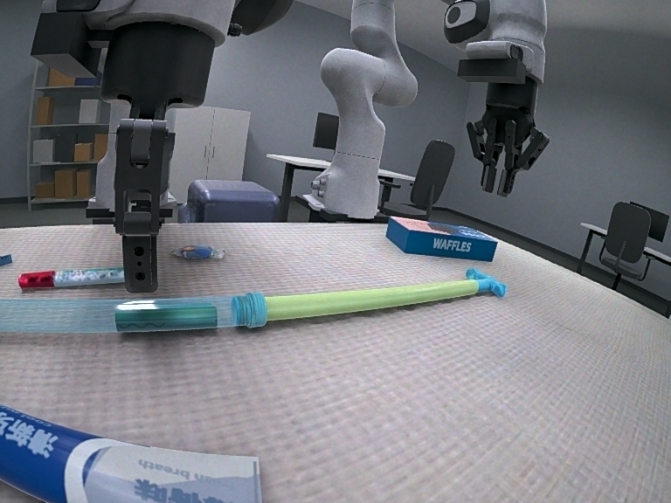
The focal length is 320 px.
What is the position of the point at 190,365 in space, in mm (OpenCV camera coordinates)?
(-104, 82, 204)

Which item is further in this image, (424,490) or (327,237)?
(327,237)

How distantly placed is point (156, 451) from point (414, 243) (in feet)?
1.657

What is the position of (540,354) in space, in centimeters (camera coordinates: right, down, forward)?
(22.0, 11.1, 28.6)

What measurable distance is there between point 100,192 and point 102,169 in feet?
0.140

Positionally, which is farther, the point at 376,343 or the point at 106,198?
the point at 106,198

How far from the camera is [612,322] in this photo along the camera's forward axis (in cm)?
39.0

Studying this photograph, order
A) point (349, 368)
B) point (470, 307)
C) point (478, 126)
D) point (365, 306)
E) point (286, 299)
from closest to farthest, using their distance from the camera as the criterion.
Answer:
1. point (349, 368)
2. point (286, 299)
3. point (365, 306)
4. point (470, 307)
5. point (478, 126)

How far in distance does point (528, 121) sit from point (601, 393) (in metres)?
0.340

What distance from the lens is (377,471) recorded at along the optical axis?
14.9 cm

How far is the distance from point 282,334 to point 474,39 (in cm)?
48.5

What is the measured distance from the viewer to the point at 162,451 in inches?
4.64

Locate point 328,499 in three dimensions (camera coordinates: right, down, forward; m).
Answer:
(-0.004, 0.124, 0.128)

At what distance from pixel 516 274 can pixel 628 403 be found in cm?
37.6

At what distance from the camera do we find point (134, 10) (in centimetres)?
11.9

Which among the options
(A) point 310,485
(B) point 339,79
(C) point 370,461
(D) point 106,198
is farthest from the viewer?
(B) point 339,79

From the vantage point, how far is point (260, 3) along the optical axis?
0.759 feet

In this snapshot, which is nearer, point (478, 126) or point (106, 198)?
point (478, 126)

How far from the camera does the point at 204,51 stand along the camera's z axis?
0.534ft

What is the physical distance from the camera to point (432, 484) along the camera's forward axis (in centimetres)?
14.1

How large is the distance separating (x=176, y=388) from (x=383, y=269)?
338 mm

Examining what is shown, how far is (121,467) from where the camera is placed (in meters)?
0.095

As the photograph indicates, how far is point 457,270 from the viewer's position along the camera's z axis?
51.9 centimetres
